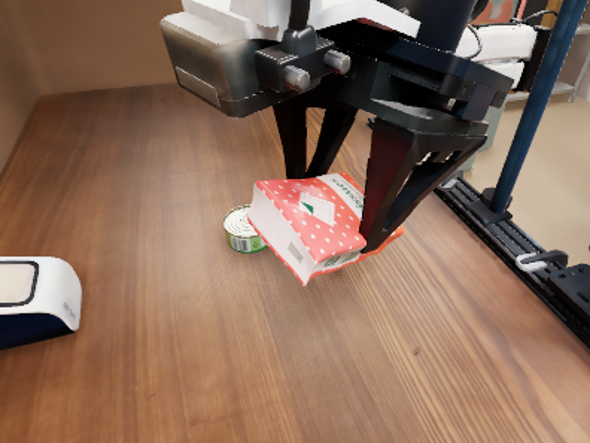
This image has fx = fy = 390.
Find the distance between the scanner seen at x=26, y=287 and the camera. 48.0 cm
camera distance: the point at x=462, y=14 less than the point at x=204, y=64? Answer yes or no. no
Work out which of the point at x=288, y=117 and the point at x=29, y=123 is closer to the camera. the point at x=288, y=117
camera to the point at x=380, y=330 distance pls 47.3 cm
